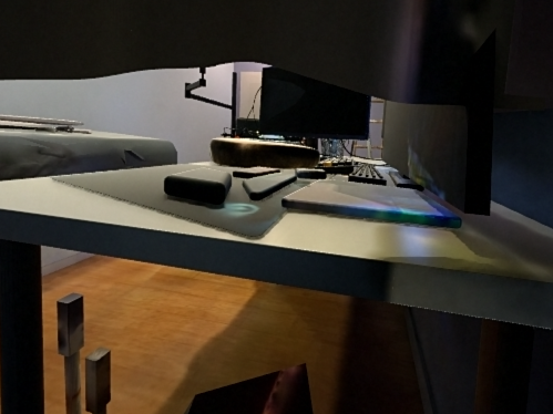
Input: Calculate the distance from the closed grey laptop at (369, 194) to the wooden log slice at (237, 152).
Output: Roughly 472 millimetres.
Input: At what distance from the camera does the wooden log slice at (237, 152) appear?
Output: Close to 728 millimetres.
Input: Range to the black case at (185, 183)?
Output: 338 millimetres.
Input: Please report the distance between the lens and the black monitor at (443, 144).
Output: Roughly 232 millimetres.
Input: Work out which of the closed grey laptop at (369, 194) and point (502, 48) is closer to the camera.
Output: I'd say point (502, 48).
